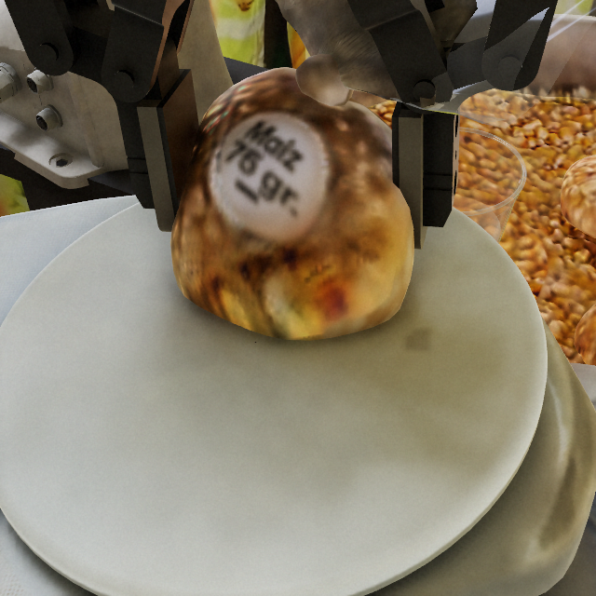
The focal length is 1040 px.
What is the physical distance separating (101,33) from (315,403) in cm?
10.0

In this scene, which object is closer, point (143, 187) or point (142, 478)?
point (142, 478)

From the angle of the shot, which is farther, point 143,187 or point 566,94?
point 566,94

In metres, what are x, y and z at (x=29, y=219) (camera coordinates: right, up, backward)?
(-0.084, 0.025, -0.326)

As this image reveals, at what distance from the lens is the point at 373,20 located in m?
0.216

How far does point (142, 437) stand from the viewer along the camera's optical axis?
24.1 cm

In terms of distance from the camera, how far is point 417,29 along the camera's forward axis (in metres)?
0.220

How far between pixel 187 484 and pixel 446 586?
0.199 feet

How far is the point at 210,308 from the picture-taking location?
265mm

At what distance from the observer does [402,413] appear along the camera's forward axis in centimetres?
23.7

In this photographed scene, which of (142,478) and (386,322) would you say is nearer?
(142,478)

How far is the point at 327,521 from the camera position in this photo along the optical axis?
0.720 feet

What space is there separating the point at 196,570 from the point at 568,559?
88mm

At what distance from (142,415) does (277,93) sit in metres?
0.085

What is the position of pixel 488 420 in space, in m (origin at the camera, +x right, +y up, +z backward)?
(0.043, -0.027, -0.233)

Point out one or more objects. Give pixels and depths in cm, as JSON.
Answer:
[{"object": "filled kernel bag", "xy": [304, 209], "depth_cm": 24.3}]

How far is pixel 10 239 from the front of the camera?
0.321 meters

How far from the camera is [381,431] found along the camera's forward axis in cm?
23.4
